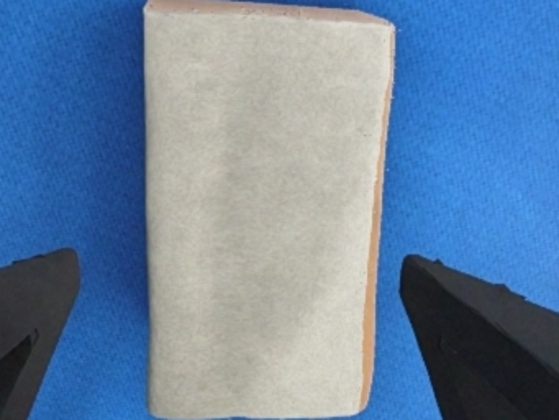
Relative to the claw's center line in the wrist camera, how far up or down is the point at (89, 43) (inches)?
Up 1.2 inches.

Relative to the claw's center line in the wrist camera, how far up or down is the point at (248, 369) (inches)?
Down 1.5 inches.

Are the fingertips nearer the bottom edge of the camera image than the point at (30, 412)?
No.

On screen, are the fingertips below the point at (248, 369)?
No.

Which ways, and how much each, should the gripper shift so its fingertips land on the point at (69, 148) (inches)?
Left 2.0 inches, then up 0.1 inches, then forward 2.3 inches.

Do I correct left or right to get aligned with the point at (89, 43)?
Left.

